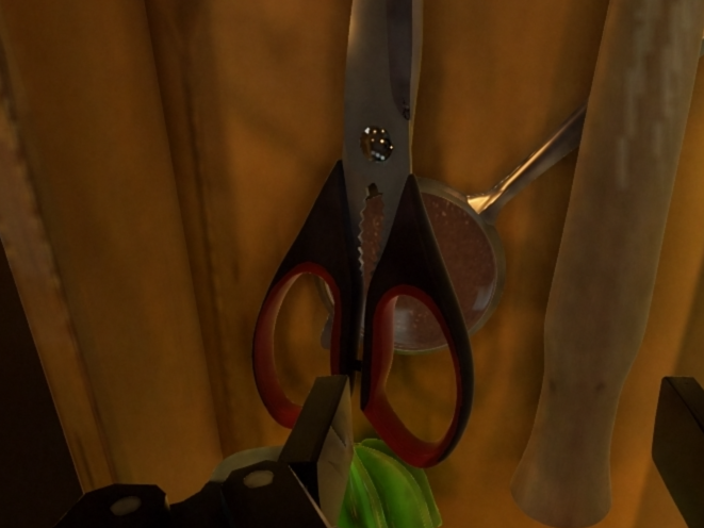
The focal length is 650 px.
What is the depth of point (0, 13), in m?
0.146
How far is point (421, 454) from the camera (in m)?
0.257
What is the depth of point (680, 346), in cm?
28.7
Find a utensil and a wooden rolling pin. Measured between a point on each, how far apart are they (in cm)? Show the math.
Utensil: pixel (390, 65), depth ≈ 20.2 cm
Wooden rolling pin: pixel (575, 348), depth ≈ 24.2 cm
Difference in the image plane ≈ 11.0 cm
Depth difference = 24.2 - 20.2 = 4.0 cm
Total distance = √(difference in the image plane² + depth difference²) = √(11.0² + 4.0²) = 11.7 cm
